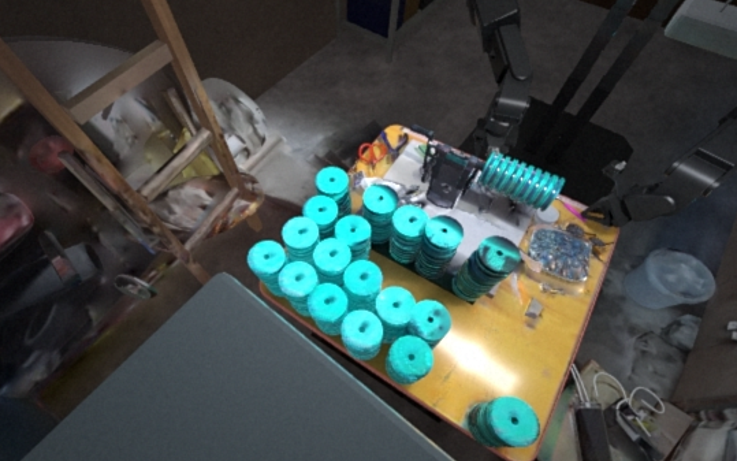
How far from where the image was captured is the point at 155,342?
0.41 m

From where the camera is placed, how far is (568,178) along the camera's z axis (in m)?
1.58

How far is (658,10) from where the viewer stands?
1123 millimetres

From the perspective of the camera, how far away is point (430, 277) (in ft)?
2.75

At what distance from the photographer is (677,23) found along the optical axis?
0.39 meters

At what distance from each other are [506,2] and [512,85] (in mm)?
197

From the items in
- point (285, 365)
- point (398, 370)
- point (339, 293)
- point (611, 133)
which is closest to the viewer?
point (285, 365)

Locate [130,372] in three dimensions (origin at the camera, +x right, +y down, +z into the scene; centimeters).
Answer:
(-28.5, 17.0, 38.6)

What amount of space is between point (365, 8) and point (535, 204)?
6.468 ft

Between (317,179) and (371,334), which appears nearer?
(371,334)

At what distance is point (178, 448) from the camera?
0.35 m

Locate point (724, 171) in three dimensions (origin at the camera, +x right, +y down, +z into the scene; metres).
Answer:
(0.627, -0.100, 0.712)

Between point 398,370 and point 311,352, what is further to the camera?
point 398,370

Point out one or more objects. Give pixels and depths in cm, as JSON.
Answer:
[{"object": "pale blue bucket", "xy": [676, 277], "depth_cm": 150.4}]

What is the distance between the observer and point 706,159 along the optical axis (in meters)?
0.74

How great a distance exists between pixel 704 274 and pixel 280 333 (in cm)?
173.2

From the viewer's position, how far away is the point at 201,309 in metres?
0.43

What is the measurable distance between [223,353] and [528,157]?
1.56m
